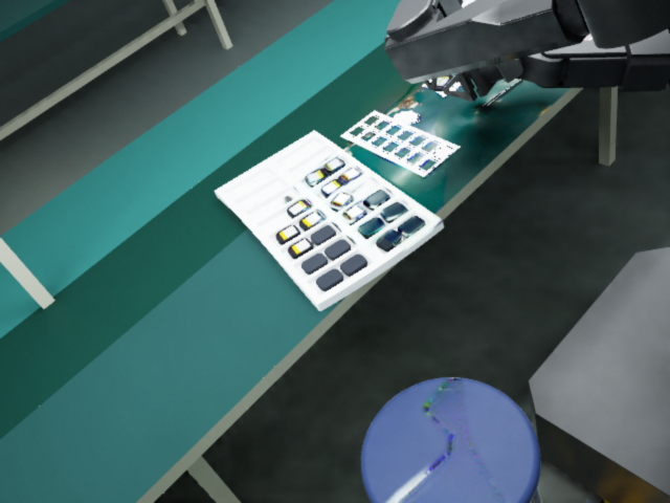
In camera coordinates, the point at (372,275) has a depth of 1.25 m.
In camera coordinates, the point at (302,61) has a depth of 1.91 m.
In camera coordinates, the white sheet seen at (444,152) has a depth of 1.45 m.
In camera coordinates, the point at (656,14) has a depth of 0.75 m.
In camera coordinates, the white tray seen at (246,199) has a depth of 1.52 m.
